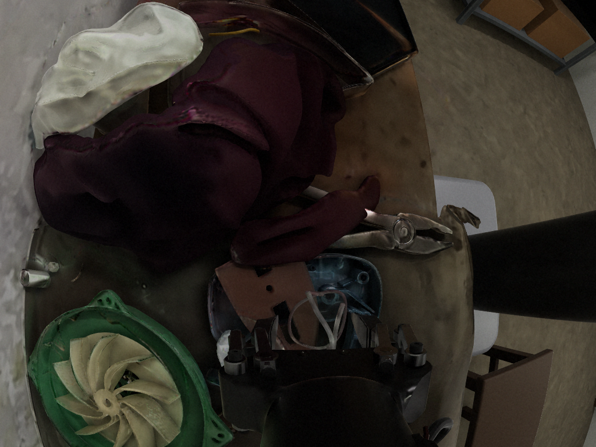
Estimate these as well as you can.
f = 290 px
- what depth is the small metal tube at (31, 281) at
Answer in a sentence.
- The depth at the small metal tube at (31, 281) is 7.9 inches.
- Out of pixel (367, 147) and the maroon cloth at (276, 138), which is closer in? Answer in a sentence.
- Of pixel (367, 147) and the maroon cloth at (276, 138), the lower depth value goes to the maroon cloth at (276, 138).
- What is the distance between the cream fan impeller at (91, 355) and the maroon cloth at (276, 138), measured point to point? Answer in a sentence.
- As the crow flies, the cream fan impeller at (91, 355) to the maroon cloth at (276, 138) is 9.0 inches.
